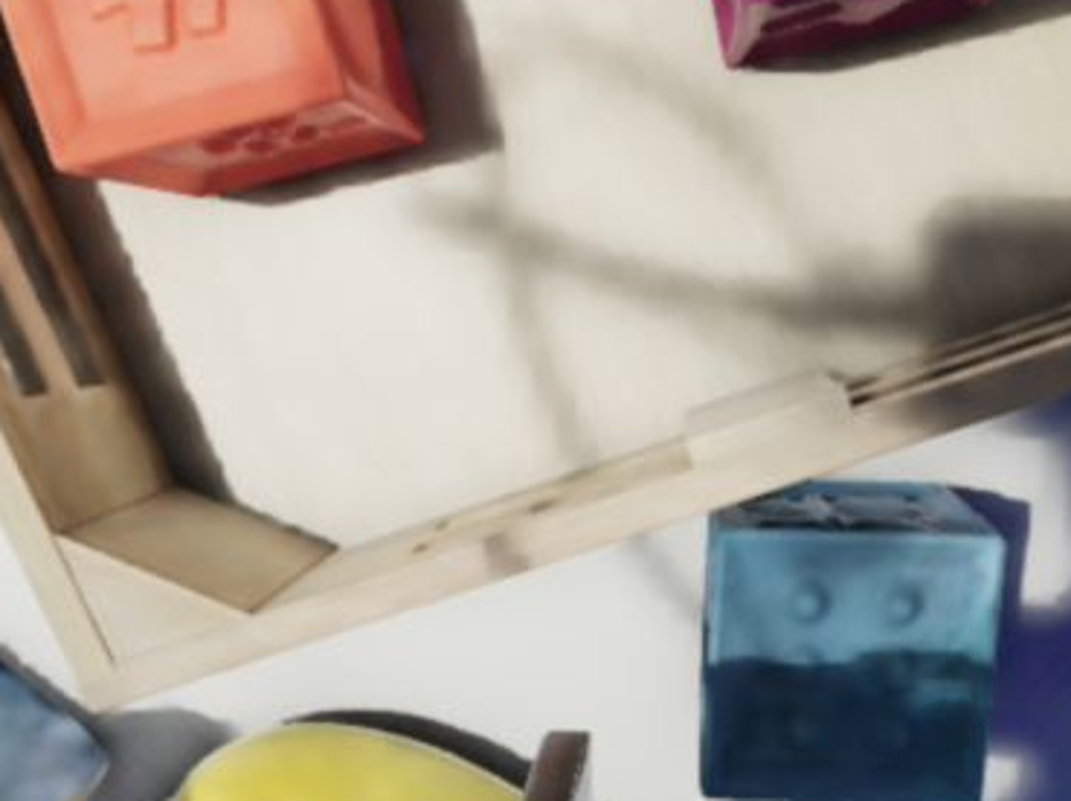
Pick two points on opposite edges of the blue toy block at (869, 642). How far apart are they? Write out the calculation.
True size ≈ 5.4 cm
Edges: (702, 635), (995, 649)
Size in pixels = √((995 − 702)² + (649 − 635)²) = 293 px
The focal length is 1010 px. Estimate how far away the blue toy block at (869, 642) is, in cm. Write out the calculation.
Distance from the camera = focal length × true size ÷ size in pixels = 1010 × 5.4 ÷ 293 = 18.6 cm
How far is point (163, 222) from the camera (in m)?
0.225
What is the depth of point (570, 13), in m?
0.212
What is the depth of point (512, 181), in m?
0.220
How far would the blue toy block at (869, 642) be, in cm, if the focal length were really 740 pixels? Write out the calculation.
Distance from the camera = focal length × true size ÷ size in pixels = 740 × 5.4 ÷ 293 = 13.6 cm
